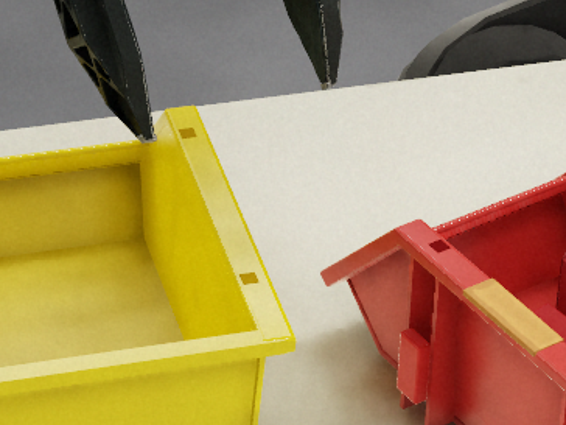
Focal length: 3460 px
Input: Estimate how far from the lens the yellow bin @ (114, 280) is. Answer in meters.
Output: 1.30
Input: I'd like the distance from the camera to the point at (125, 245). Answer in meters.
Output: 1.32
Input: Between the point at (252, 159) and the point at (249, 16), which is further from where the shot was taken?
Output: point at (249, 16)
Input: Can you tell if the point at (265, 276) is closer to the camera than the point at (248, 24)? Yes or no?
Output: Yes.
Input: The point at (244, 59) or the point at (470, 69), which one's closer?
Output: point at (470, 69)
